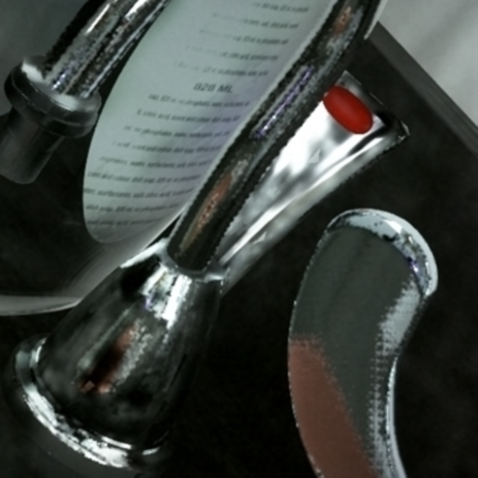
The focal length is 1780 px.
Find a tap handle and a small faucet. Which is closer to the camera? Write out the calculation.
Tap handle: pixel (329, 339), depth ≈ 36.3 cm
Small faucet: pixel (120, 351), depth ≈ 42.6 cm
Comparison: 36.3 < 42.6
Answer: tap handle
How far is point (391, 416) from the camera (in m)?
0.360
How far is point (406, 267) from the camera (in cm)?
35.2
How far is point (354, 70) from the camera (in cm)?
47.9
